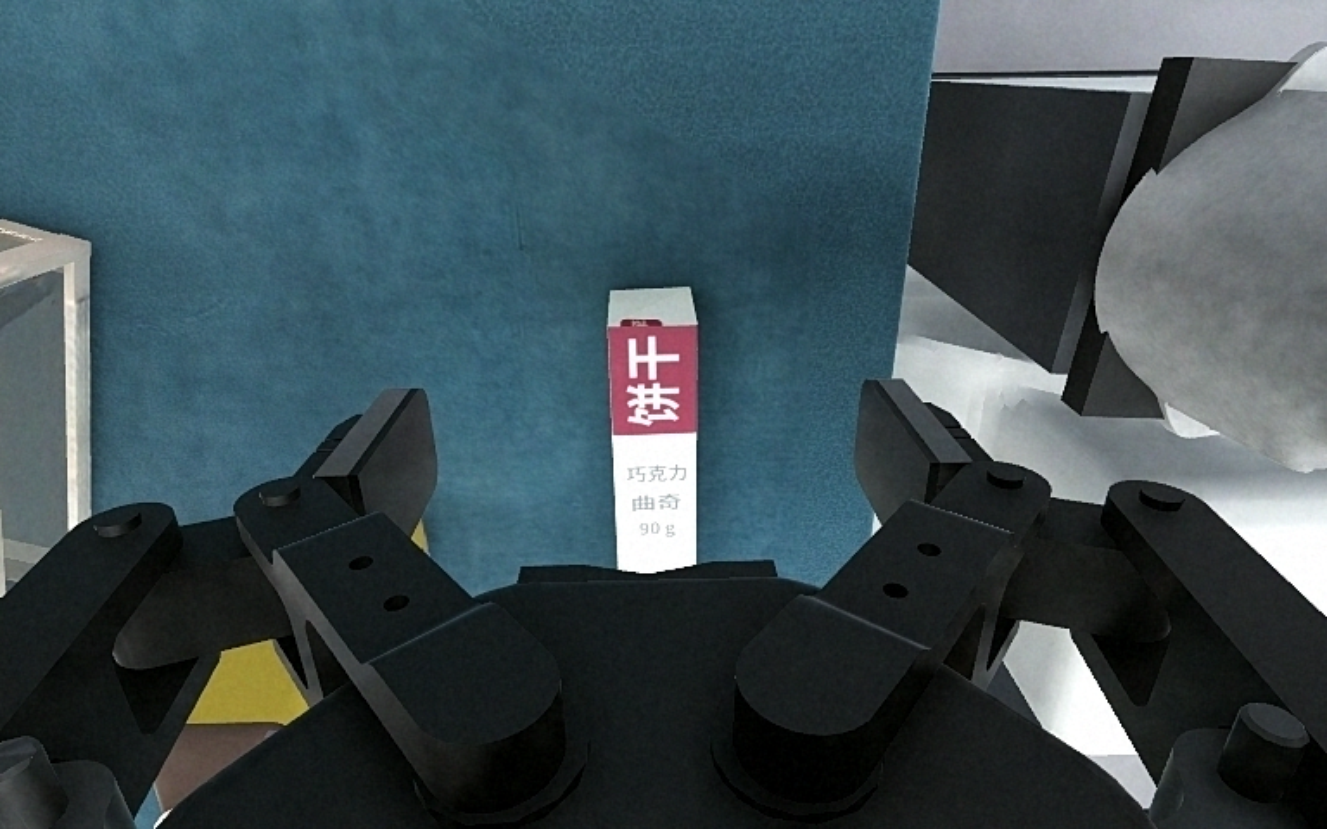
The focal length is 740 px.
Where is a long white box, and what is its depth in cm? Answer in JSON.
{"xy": [662, 405], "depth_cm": 35.3}
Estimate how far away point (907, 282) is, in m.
0.719
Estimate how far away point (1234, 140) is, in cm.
31.9
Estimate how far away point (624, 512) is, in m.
0.376
